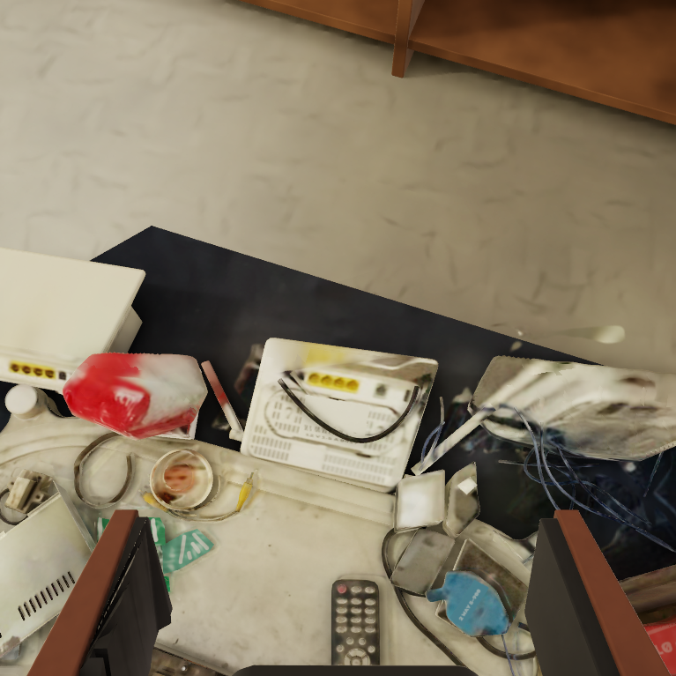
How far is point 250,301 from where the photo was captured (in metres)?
0.98

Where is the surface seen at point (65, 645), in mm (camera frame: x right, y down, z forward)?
(-40, 46, 105)

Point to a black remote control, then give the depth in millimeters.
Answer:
(360,620), 795 millimeters

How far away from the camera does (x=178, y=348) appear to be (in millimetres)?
957

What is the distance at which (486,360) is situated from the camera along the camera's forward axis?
95.1 cm

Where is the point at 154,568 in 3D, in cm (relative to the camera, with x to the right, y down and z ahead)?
(-3.5, 4.4, 13.4)

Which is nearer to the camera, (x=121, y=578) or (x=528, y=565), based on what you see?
(x=121, y=578)

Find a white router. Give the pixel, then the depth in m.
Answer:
(334, 386), 0.866 m

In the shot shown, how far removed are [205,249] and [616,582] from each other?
3.081 ft

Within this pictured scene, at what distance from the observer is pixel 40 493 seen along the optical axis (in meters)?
0.84

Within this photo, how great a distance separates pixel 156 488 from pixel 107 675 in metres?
0.76

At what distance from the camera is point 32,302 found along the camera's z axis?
0.88m

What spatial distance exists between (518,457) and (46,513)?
0.58 meters

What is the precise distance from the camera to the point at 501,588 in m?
0.80

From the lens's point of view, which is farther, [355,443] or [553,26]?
[553,26]

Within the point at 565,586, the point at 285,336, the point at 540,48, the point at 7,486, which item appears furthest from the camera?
the point at 540,48

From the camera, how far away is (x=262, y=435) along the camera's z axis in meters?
0.87

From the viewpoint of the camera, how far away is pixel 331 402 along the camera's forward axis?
34.06 inches

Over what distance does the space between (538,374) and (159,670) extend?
1.832 feet

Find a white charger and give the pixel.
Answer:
(409,514)
